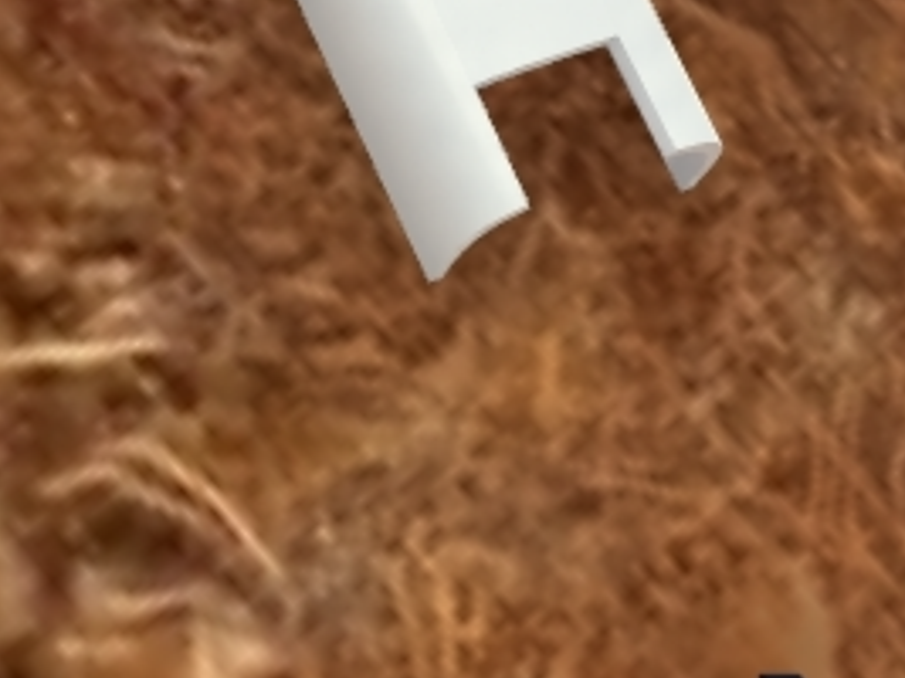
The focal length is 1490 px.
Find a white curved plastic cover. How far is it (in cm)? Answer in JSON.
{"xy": [479, 32], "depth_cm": 20.0}
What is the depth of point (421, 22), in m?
0.201
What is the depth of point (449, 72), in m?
0.199
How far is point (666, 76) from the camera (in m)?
0.204
